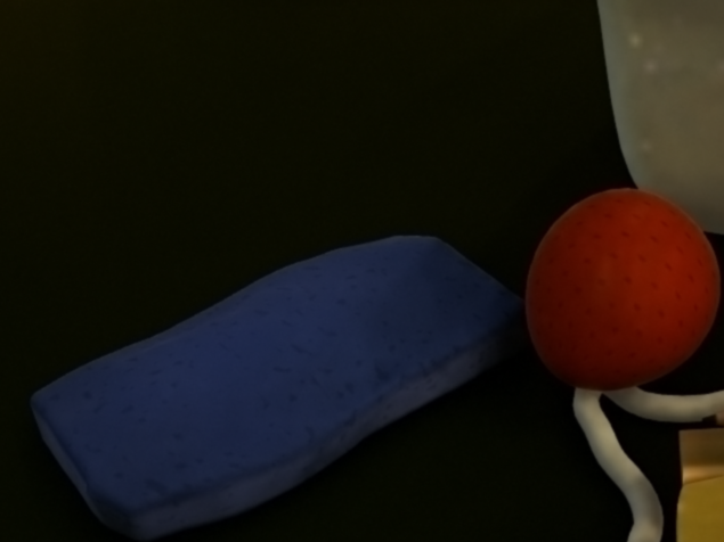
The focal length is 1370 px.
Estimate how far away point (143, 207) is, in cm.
45.1
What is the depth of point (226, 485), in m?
0.30
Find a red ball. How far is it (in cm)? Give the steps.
Pixel: (649, 301)
Endpoints: (526, 315), (716, 261)
Apparent span = sqrt((716 - 526)^2 + (315 - 261)^2) = 198 px
Physical span ≈ 4.7 cm
Depth = focal length * physical span / apparent span = 1370 * 4.7 / 198 = 32.5 cm
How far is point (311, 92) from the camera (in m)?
0.52
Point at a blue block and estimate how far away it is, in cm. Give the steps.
Pixel: (397, 312)
Endpoints: (73, 483), (493, 277)
Apparent span = sqrt((493 - 73)^2 + (483 - 277)^2) = 468 px
Physical span ≈ 11.6 cm
Depth = focal length * physical span / apparent span = 1370 * 11.6 / 468 = 34.0 cm
